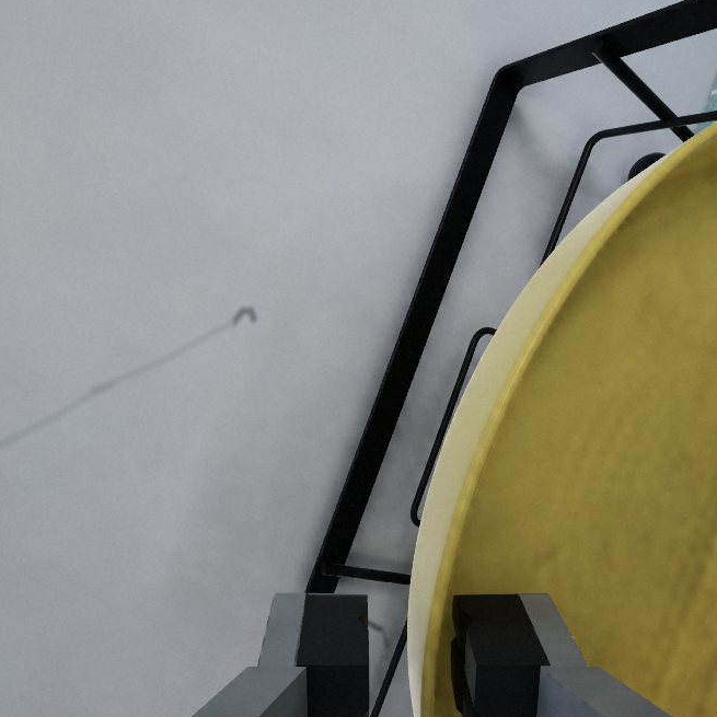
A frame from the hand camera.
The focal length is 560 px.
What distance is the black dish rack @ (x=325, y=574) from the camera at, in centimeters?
22.5cm
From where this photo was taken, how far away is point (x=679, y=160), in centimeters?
8.4cm
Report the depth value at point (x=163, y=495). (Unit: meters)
0.198m
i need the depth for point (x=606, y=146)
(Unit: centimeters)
26.4cm
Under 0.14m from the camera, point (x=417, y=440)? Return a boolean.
False
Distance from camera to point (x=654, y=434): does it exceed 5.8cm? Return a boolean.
True
